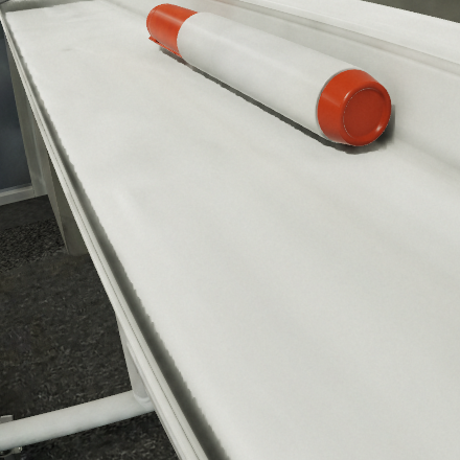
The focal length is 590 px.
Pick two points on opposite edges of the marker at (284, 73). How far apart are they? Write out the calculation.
Physical span ≈ 1.8 cm
Endpoints: (268, 107), (299, 45)
Span in pixels = √((299 - 268)² + (107 - 45)²) = 69 px
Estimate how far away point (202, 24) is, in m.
0.187
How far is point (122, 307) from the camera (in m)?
0.069
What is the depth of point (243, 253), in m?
0.094
